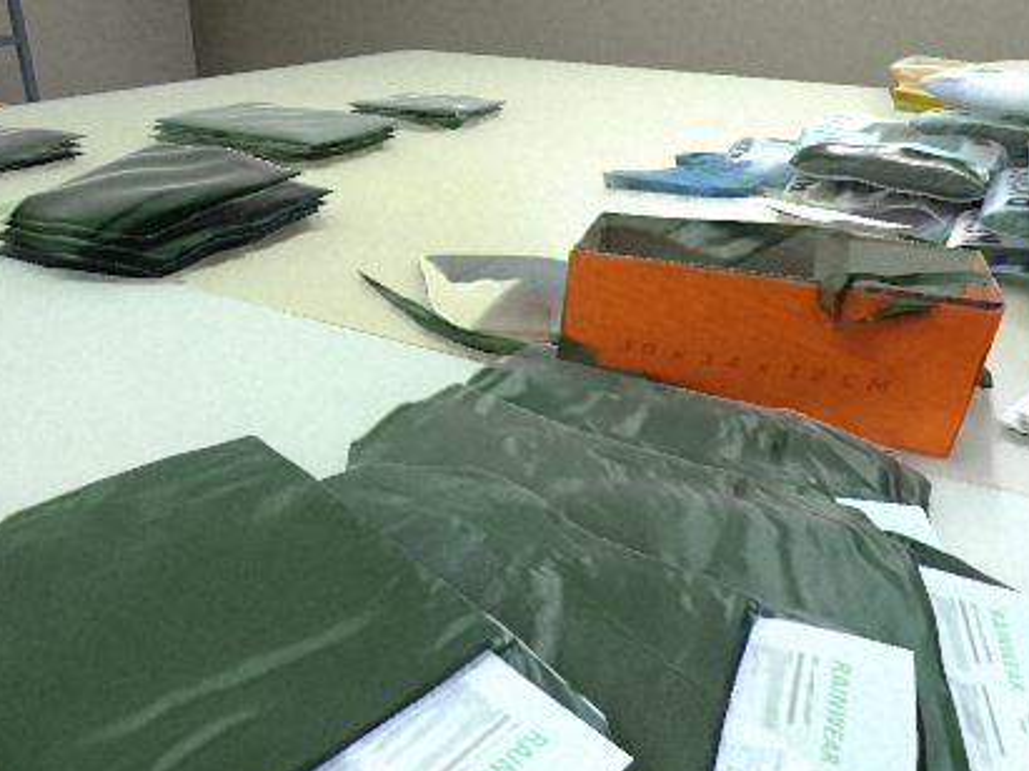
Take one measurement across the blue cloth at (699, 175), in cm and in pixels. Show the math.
Real size ≈ 24.0 cm
Edges: (603, 175), (756, 175)
Size in the image = 756 - 603 = 153 px
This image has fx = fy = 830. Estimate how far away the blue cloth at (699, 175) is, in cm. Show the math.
Distance from the camera = focal length * real size / size in the image = 830 * 24.0 / 153 = 130.2 cm
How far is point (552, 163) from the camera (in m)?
1.476
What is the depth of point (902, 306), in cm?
55.9
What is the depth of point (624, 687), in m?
0.380
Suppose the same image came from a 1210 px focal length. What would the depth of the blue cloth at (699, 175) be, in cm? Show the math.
Distance from the camera = focal length * real size / size in the image = 1210 * 24.0 / 153 = 189.8 cm
